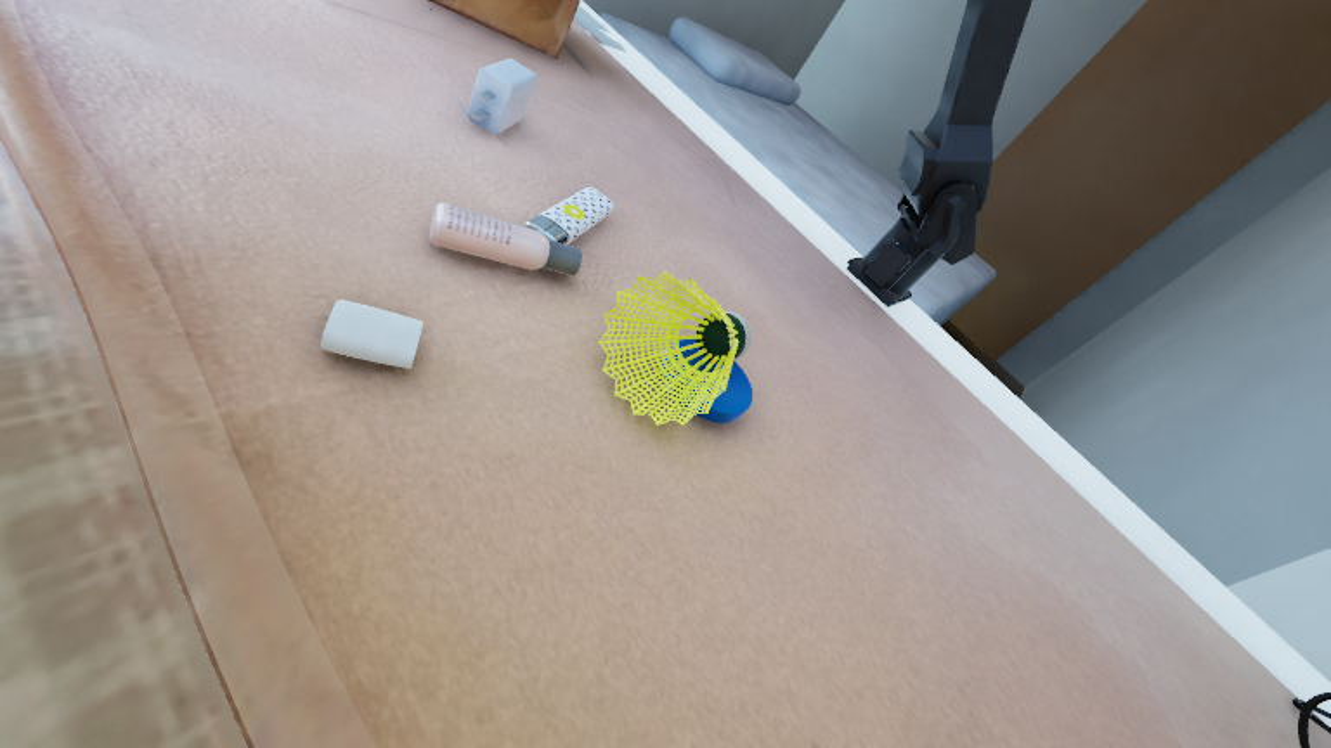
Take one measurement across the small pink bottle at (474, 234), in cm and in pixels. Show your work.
Actual span ≈ 5.6 cm
Endpoints: (431, 221), (547, 256)
Span in pixels = sqrt((547 - 431)^2 + (256 - 221)^2) = 121 px
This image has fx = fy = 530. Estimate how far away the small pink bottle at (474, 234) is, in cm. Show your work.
Distance from the camera = focal length * actual span / span in pixels = 530 * 5.6 / 121 = 24.5 cm
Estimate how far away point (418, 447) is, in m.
0.186
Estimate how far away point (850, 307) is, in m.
0.489
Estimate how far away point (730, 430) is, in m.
0.279
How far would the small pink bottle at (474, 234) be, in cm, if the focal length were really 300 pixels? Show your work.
Distance from the camera = focal length * actual span / span in pixels = 300 * 5.6 / 121 = 13.9 cm
